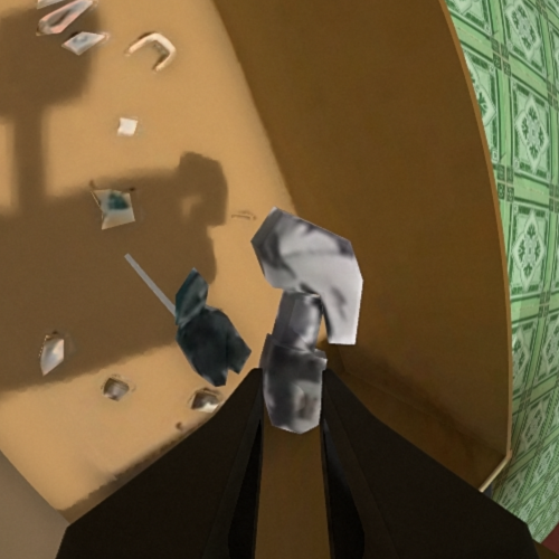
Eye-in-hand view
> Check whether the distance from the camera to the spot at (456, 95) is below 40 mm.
no
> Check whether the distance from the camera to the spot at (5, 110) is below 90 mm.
no
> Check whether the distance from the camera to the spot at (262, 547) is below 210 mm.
yes
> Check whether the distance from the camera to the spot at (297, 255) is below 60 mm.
no
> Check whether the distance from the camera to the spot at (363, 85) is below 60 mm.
no
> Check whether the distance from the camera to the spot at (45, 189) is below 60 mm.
no
